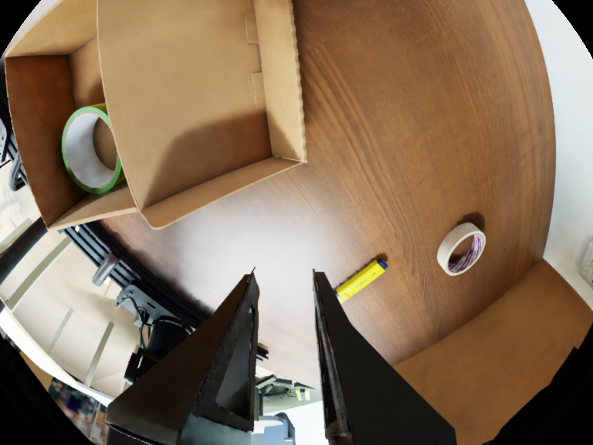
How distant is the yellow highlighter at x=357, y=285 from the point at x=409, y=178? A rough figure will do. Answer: About 17 centimeters.
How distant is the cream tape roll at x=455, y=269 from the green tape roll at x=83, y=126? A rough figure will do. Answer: About 56 centimeters.
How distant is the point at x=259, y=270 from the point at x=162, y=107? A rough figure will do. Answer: About 23 centimeters.
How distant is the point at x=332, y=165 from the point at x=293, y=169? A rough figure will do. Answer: About 4 centimeters.
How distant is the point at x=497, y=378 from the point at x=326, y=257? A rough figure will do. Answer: About 56 centimeters.
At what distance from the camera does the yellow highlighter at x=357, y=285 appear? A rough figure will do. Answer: About 32 centimeters.
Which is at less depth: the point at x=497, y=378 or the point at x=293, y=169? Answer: The point at x=293, y=169.
